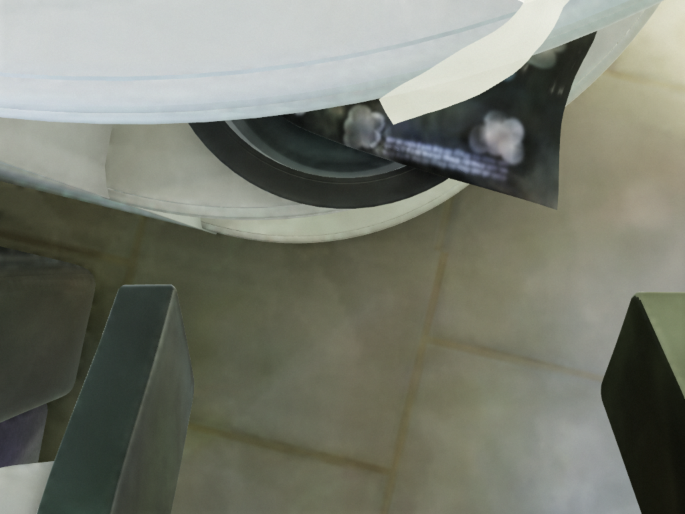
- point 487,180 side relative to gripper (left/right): right
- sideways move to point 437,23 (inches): right: 0.4
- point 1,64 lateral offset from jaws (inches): left: 3.0
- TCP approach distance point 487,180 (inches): 7.7
